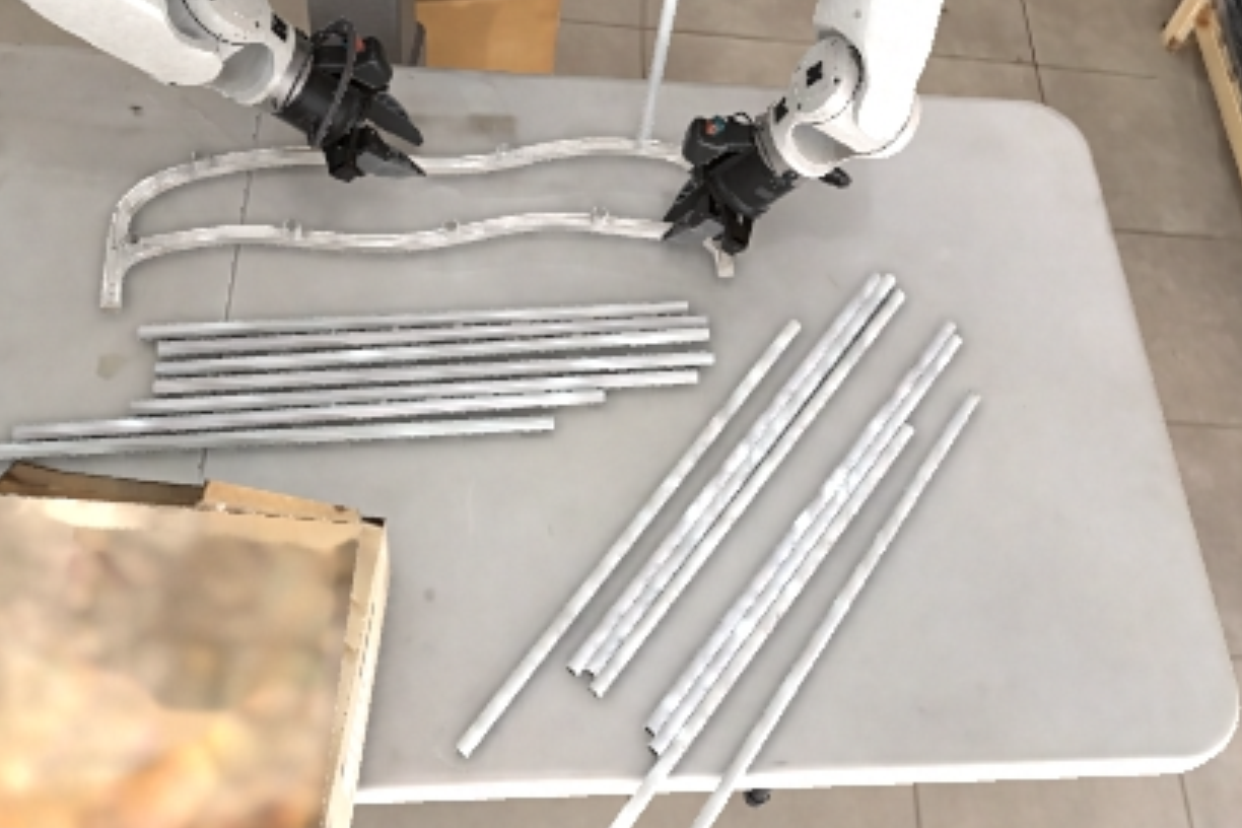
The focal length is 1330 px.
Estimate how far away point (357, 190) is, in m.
1.303
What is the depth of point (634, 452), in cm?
119.1
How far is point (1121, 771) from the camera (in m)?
1.120
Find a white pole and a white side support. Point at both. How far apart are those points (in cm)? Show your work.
White pole: pixel (217, 348), depth: about 117.4 cm
White side support: pixel (202, 165), depth: about 126.9 cm
Gap in the image plane: about 17.3 cm
Depth gap = 126.9 - 117.4 = 9.5 cm
Straight-line distance = sqrt(gap in the image plane^2 + depth gap^2) = sqrt(17.3^2 + 9.5^2) = 19.7 cm
